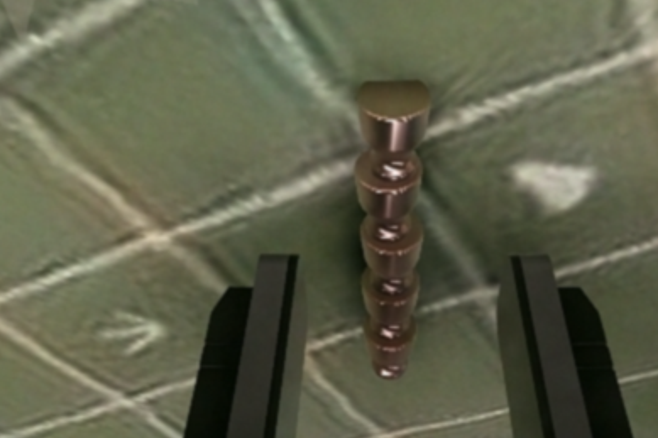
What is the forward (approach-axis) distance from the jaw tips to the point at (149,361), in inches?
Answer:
Around 0.8 inches to go.
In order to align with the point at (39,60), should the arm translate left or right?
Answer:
Left.
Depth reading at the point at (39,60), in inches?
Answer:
Roughly 4.5 inches.
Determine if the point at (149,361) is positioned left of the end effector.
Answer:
Yes.
